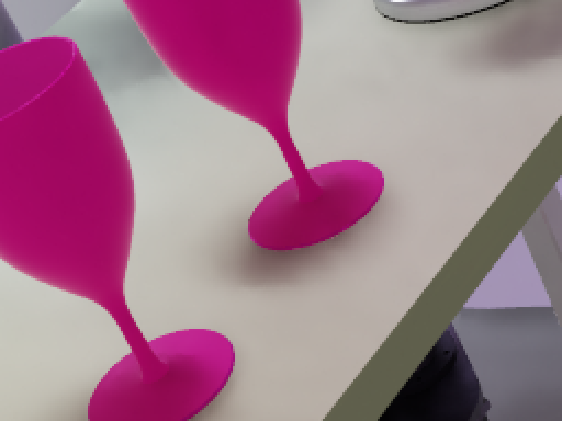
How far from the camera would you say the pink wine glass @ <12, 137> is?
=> 58.3 centimeters.
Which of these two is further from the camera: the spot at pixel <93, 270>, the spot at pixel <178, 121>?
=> The spot at pixel <178, 121>.
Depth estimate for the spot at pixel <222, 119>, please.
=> 90.8 centimeters.
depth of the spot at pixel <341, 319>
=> 68.0 centimeters.
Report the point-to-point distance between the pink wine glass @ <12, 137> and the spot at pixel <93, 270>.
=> 7.9 centimeters.
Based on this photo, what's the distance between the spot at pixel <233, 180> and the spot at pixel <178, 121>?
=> 11.1 centimeters.
